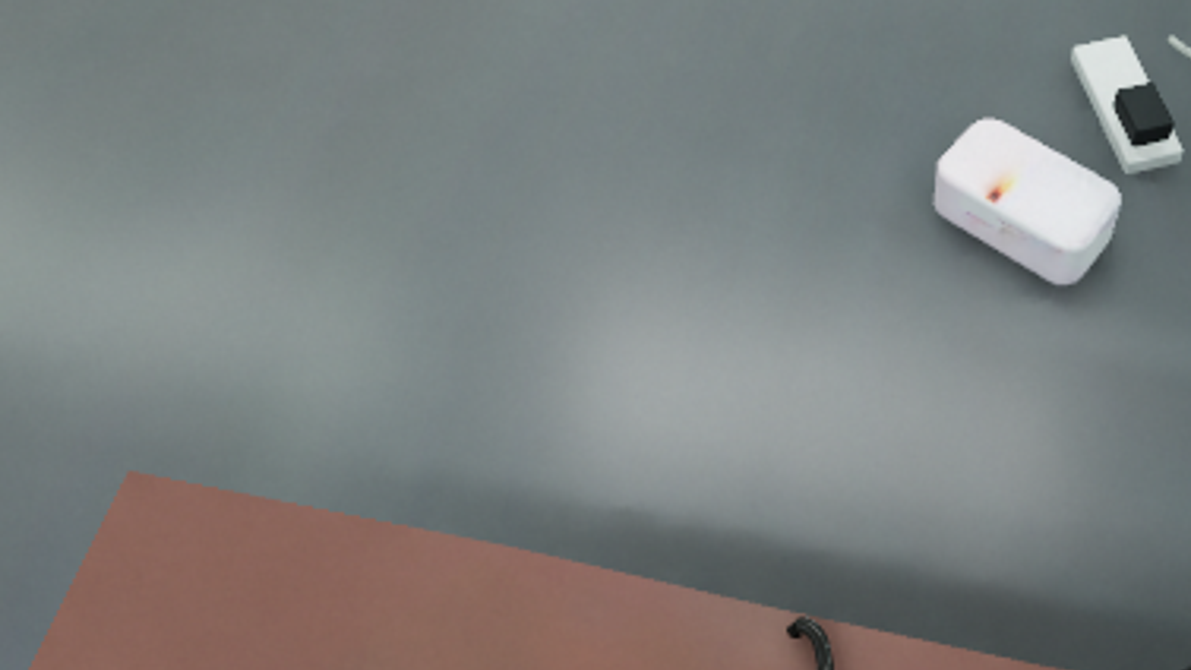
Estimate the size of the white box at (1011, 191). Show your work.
True size: about 23.7 cm
Edge pixels: (945, 152), (1102, 246)
Size in the image = sqrt((1102 - 945)^2 + (246 - 152)^2) = 183 px
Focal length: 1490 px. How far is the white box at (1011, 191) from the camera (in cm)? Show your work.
Distance from the camera = focal length * true size / size in the image = 1490 * 23.7 / 183 = 193.0 cm
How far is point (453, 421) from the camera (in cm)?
189.1
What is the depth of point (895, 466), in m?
1.829
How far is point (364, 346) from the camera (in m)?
1.956
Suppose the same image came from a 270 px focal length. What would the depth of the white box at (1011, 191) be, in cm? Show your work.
Distance from the camera = focal length * true size / size in the image = 270 * 23.7 / 183 = 35.0 cm
